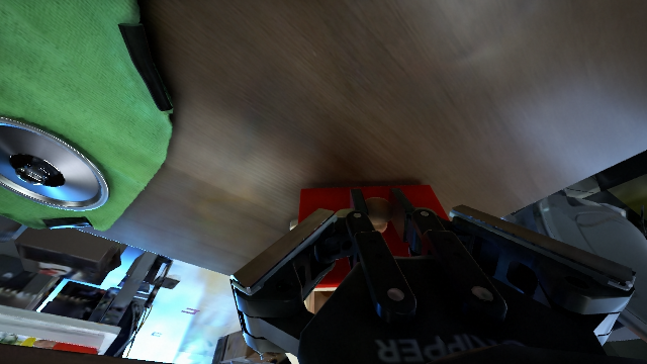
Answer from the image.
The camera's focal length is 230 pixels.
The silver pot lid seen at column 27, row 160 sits 7.2 in from the camera.
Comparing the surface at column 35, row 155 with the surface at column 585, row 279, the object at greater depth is the surface at column 35, row 155.
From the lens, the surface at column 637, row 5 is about 5.0 in away.
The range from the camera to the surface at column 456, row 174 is 8.3 in.
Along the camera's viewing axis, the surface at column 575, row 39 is 5.4 in out.
